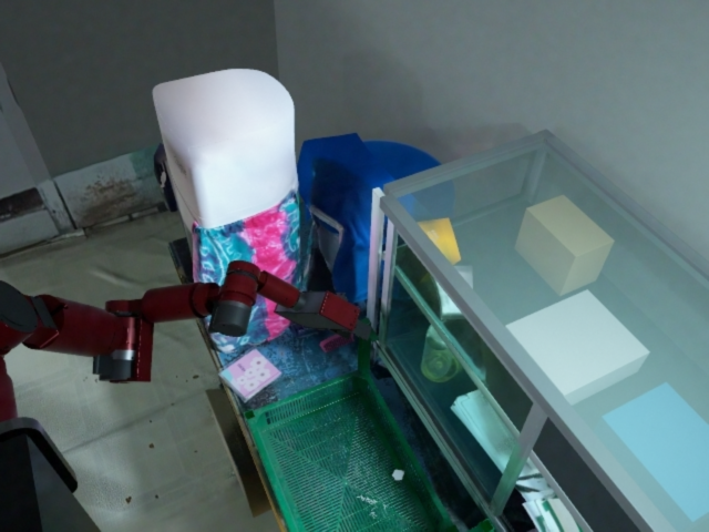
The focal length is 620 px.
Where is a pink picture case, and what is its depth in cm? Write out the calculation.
Position in the image: (246, 370)
Opposite edges: (231, 387), (269, 360)
Span in pixels = sqrt((269 - 231)^2 + (387 - 360)^2) = 47 px
Physical span ≈ 10.9 cm
Depth = focal length * physical span / span in pixels = 620 * 10.9 / 47 = 143.8 cm
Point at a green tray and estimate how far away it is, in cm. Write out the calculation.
Position in the image: (273, 469)
Opposite edges: (277, 501), (410, 448)
Span in pixels = sqrt((410 - 277)^2 + (501 - 448)^2) = 143 px
Physical span ≈ 29.1 cm
Depth = focal length * physical span / span in pixels = 620 * 29.1 / 143 = 126.2 cm
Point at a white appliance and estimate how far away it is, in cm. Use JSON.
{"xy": [214, 129], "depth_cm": 111.8}
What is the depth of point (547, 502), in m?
1.047
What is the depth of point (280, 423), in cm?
139.2
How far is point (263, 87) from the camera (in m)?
1.224
